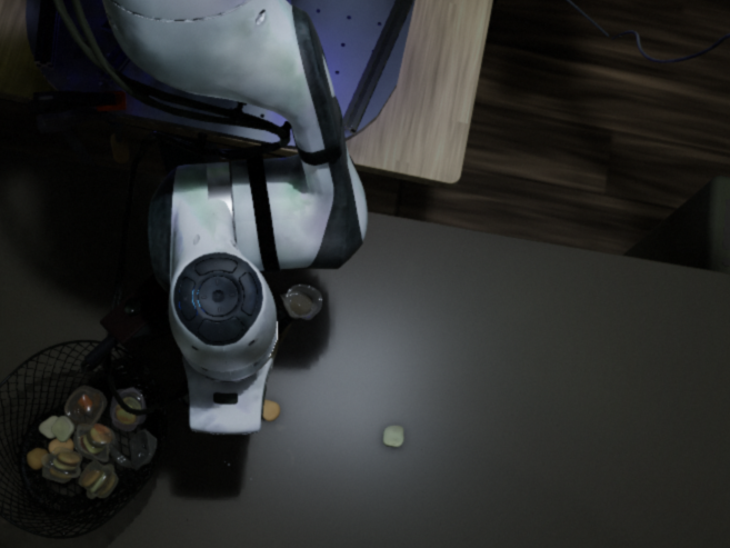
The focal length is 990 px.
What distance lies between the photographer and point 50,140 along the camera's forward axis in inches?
83.47

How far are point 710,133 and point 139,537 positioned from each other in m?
1.692

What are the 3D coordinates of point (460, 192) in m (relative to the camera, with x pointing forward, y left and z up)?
(2.164, -0.210, 0.178)

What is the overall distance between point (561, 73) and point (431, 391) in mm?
1340

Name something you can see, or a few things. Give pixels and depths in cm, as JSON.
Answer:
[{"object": "clear plastic container", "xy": [85, 399], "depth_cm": 105.0}, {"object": "clear plastic wrapper", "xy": [137, 460], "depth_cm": 106.1}, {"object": "clear plastic package", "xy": [69, 466], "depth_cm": 103.1}, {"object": "black basket", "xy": [27, 472], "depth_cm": 105.7}]

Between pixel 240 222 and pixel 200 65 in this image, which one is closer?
pixel 200 65

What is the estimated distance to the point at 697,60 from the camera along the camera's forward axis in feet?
7.536

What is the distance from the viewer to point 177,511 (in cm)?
106.2

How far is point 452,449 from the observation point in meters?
1.103

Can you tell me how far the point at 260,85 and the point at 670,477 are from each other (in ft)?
2.313

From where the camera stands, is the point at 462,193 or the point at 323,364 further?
the point at 462,193

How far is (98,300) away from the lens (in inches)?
43.90

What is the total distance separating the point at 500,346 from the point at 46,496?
0.527 metres

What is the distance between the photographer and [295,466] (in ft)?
3.557

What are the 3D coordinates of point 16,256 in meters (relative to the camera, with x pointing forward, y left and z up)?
(1.121, 0.394, 0.020)

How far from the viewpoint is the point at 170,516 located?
1.060 meters

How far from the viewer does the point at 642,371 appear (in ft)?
3.750

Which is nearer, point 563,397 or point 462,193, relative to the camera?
point 563,397
